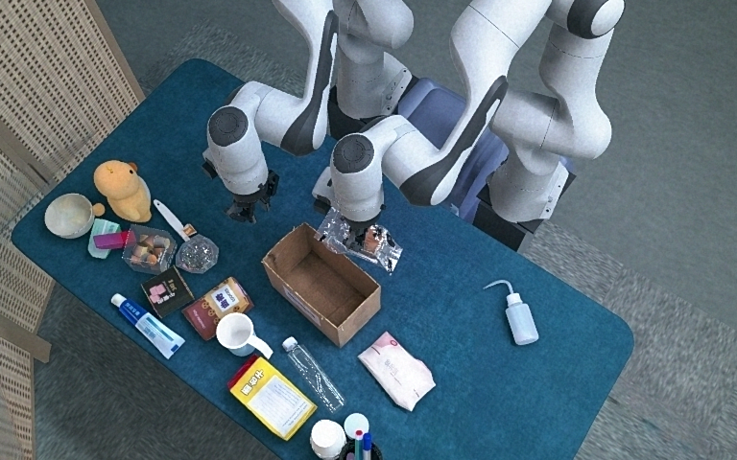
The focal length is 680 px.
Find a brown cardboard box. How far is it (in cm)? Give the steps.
Location: (297, 272)
Edge pixels: (278, 241), (366, 322)
Apparent size = √((366 - 278)² + (322 - 241)²) = 120 px
Real size ≈ 27.5 cm
Distance = focal length · real size / apparent size = 680 · 27.5 / 120 = 155.8 cm
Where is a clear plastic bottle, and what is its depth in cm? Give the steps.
Location: (310, 377)
Edge pixels: (291, 346), (340, 409)
Apparent size = √((340 - 291)² + (409 - 346)²) = 80 px
Real size ≈ 17.7 cm
Distance = focal length · real size / apparent size = 680 · 17.7 / 80 = 150.4 cm
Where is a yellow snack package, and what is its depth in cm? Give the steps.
Location: (280, 394)
Edge pixels: (240, 369), (301, 425)
Apparent size = √((301 - 240)² + (425 - 369)²) = 83 px
Real size ≈ 18.4 cm
Distance = focal length · real size / apparent size = 680 · 18.4 / 83 = 150.7 cm
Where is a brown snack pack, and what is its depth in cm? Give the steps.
Location: (200, 310)
Edge pixels: (193, 326), (244, 290)
Apparent size = √((244 - 193)² + (326 - 290)²) = 62 px
Real size ≈ 14.0 cm
Distance = focal length · real size / apparent size = 680 · 14.0 / 62 = 153.5 cm
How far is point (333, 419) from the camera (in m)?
1.487
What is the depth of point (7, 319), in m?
2.042
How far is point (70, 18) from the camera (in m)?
2.026
